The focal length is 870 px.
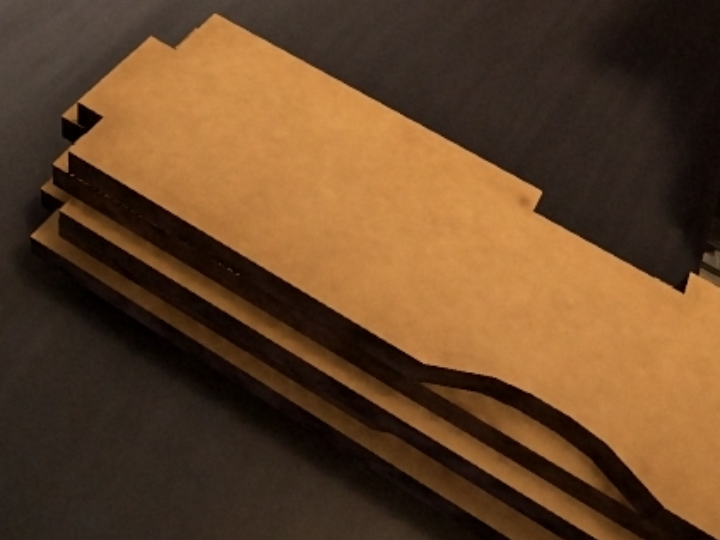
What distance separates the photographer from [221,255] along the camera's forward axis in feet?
0.23

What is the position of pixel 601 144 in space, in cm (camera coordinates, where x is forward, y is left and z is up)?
(11.1, -3.1, 1.6)

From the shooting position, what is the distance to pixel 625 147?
112 mm

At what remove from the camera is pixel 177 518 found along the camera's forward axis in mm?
76

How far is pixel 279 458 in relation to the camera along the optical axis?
0.08 metres

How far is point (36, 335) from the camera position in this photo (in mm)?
80

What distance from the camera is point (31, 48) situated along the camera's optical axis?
9.7 cm

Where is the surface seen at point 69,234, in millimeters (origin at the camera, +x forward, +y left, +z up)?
(75, 25, 3)

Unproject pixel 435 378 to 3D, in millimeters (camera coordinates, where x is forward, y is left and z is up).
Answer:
(69, -6, -8)

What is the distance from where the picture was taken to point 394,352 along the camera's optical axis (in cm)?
6.8

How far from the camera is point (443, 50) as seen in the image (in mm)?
114

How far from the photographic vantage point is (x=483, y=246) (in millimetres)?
74
